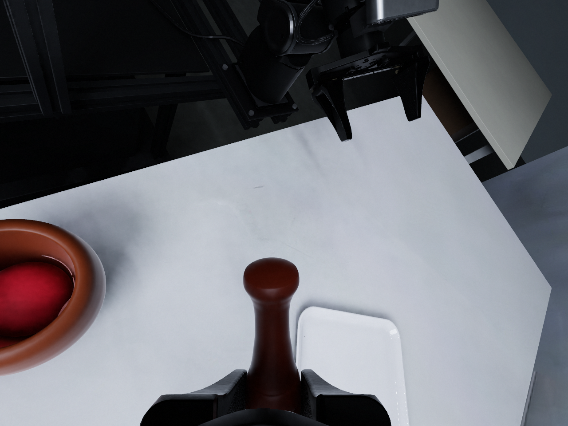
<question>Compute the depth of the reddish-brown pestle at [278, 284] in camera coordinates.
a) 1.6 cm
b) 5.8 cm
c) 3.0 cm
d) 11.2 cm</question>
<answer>d)</answer>
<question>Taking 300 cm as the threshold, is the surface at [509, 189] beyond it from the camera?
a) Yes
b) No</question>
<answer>b)</answer>
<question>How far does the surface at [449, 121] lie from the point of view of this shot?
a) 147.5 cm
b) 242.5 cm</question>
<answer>a)</answer>
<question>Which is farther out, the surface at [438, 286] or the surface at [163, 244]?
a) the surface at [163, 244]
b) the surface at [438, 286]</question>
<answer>b)</answer>
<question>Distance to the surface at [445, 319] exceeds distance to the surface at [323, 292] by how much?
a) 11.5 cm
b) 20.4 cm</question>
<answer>a)</answer>
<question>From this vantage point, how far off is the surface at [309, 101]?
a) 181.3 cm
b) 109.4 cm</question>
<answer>a)</answer>
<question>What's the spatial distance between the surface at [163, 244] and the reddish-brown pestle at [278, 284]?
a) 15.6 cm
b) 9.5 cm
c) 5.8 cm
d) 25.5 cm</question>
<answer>d)</answer>
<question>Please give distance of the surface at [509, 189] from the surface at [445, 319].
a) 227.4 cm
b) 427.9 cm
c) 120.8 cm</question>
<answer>c)</answer>
